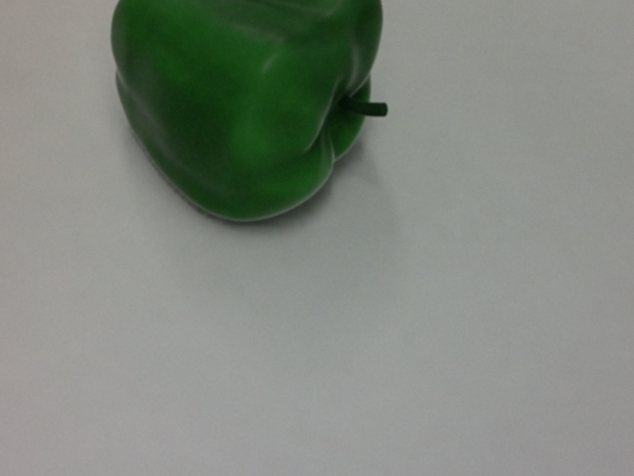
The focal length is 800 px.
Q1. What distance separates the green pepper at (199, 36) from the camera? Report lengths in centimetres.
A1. Approximately 24.1 cm

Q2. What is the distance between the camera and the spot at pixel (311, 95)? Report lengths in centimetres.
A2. Approximately 24.5 cm

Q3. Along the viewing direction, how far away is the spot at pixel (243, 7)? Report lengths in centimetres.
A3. Approximately 24.9 cm

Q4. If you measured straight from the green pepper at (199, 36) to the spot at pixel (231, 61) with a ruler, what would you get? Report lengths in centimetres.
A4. Approximately 1.4 cm

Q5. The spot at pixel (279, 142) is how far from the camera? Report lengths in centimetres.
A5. Approximately 24.5 cm

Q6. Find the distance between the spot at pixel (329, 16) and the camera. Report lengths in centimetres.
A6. Approximately 24.8 cm

